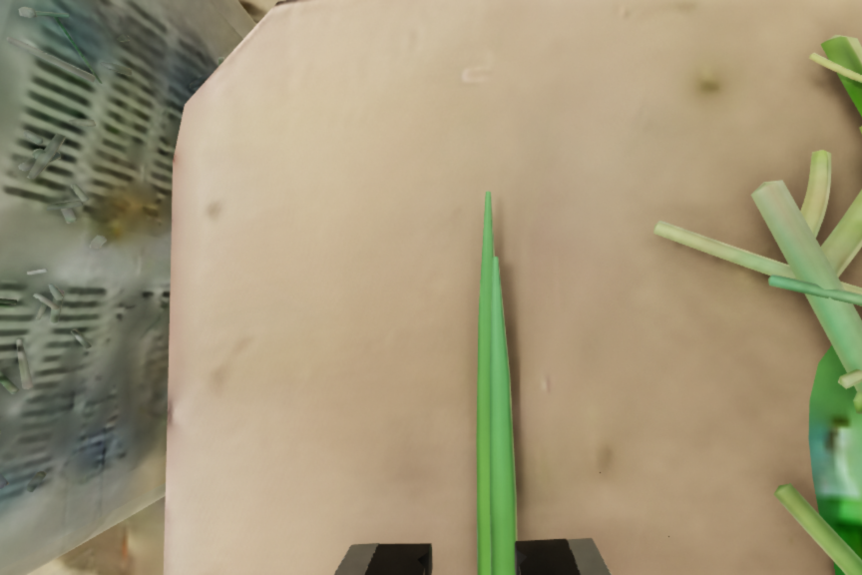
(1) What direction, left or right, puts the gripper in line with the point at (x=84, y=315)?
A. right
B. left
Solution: B. left
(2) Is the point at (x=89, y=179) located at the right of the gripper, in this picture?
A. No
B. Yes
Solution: A. No
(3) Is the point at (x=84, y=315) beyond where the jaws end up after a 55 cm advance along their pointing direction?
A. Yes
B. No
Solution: B. No
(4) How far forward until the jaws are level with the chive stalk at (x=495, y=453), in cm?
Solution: 1.7 cm
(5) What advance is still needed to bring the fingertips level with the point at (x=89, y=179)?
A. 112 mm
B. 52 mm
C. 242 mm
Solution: C. 242 mm
